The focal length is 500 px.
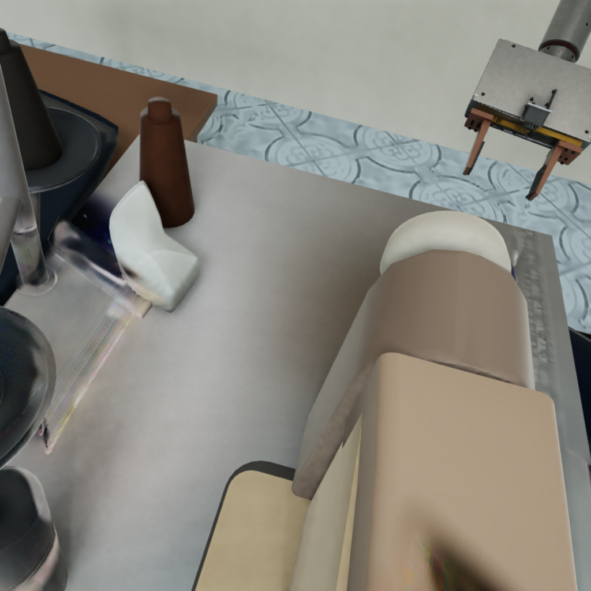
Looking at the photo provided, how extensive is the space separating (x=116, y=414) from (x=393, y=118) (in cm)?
188.8

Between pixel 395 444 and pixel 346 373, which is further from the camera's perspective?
pixel 346 373

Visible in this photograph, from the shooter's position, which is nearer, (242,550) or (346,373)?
(346,373)

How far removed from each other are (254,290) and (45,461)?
0.763ft

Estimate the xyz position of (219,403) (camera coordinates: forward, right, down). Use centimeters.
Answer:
(42.1, -6.3, 9.0)

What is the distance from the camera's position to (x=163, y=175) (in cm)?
49.3

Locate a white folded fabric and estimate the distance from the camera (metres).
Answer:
(156, 277), 0.439 metres

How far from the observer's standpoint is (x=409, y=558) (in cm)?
16.3

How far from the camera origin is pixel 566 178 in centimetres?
204.7

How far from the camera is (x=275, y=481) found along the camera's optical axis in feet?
1.266

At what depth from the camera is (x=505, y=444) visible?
19.5cm

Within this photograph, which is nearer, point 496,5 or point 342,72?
point 496,5

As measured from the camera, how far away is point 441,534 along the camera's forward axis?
169mm

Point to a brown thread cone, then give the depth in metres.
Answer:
(162, 176), 0.494 metres

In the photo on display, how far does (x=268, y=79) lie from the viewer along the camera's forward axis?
6.634ft

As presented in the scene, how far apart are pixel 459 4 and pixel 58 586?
191.2cm

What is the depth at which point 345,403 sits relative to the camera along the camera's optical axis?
0.871 ft

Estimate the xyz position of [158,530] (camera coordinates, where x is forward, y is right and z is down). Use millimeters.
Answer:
(354, -96, 165)

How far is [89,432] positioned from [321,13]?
1.805 meters
